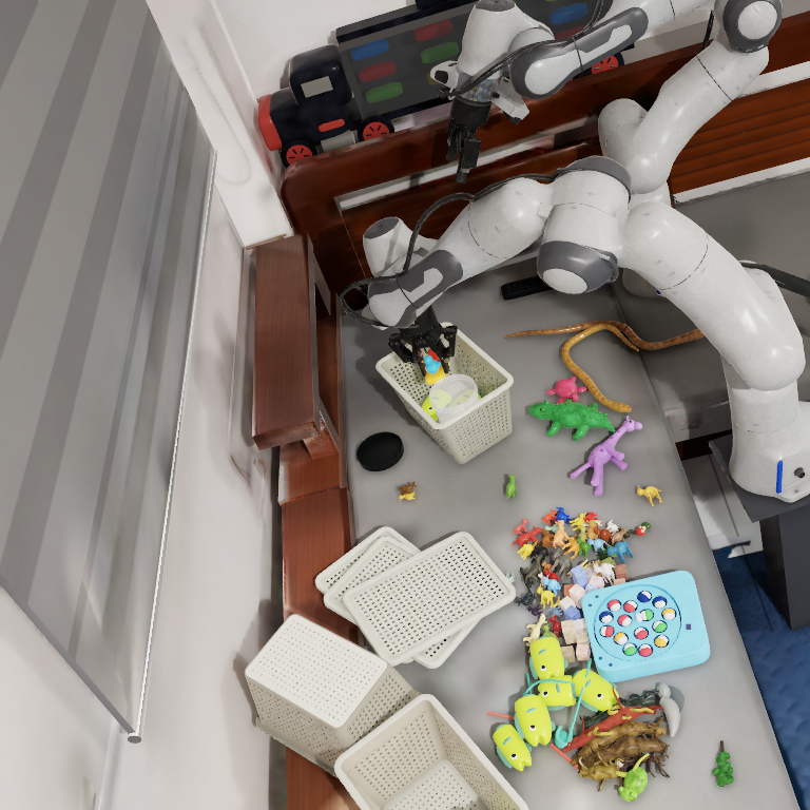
| distance camera to the basket lid at (417, 649) | 1.91 m |
| estimated 3D distance, the rubber creature at (606, 773) to the basket lid at (417, 649) | 0.38 m |
| the blue fishing game at (680, 629)_width | 0.18 m |
| the basket lid at (417, 649) longest dimension | 0.26 m |
